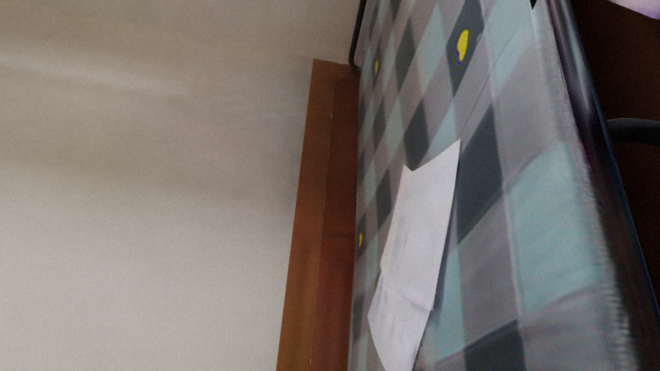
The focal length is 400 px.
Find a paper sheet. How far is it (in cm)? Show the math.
Pixel: (409, 252)
Opposite edges: (407, 299), (432, 159)
Apparent span = sqrt((432 - 407)^2 + (299 - 159)^2) = 142 px
True span: about 21.3 cm
Distance = focal length * true span / apparent span = 400 * 21.3 / 142 = 60.0 cm
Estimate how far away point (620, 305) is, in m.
0.223
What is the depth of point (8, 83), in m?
1.256
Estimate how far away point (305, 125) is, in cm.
139.4
